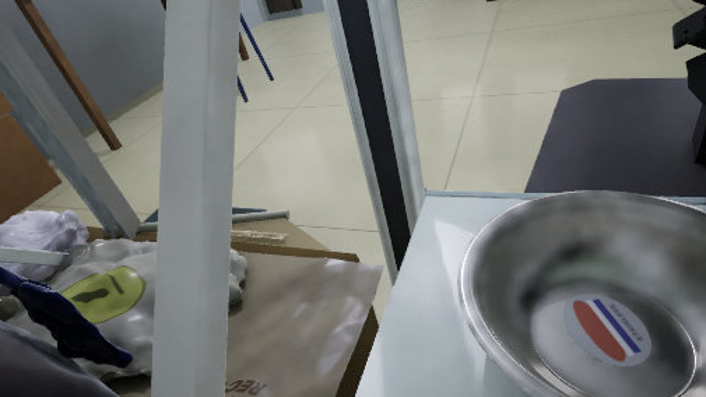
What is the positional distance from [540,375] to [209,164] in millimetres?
213

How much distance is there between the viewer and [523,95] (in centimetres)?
149.2

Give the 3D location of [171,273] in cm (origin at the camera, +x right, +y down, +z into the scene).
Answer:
(-7.0, 2.9, 15.7)

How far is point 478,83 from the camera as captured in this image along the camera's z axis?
166.8 cm

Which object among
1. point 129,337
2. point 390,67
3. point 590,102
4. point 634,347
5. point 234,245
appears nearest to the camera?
point 634,347

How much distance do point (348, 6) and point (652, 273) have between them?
0.906 ft

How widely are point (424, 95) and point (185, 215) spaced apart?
1634mm

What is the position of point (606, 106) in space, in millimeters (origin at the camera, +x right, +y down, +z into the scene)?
(526, -191, 847)

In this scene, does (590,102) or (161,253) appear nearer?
(161,253)

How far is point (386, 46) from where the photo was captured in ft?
0.988

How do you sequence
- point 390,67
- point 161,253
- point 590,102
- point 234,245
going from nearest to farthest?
point 161,253 < point 390,67 < point 234,245 < point 590,102

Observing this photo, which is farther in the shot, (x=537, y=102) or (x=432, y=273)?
(x=537, y=102)

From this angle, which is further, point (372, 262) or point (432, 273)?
point (372, 262)

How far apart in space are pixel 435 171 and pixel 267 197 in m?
0.540

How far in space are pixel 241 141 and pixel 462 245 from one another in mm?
1522

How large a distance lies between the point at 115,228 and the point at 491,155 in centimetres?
100.2

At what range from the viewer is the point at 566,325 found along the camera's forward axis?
26.2 centimetres

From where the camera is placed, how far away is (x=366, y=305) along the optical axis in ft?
1.391

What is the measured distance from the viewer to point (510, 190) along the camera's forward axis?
42.36 inches

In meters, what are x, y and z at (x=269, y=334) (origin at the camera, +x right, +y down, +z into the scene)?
(-0.087, 0.141, 0.420)

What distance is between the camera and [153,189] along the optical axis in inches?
60.95

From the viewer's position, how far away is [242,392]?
0.366 m

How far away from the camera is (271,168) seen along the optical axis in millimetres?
1472
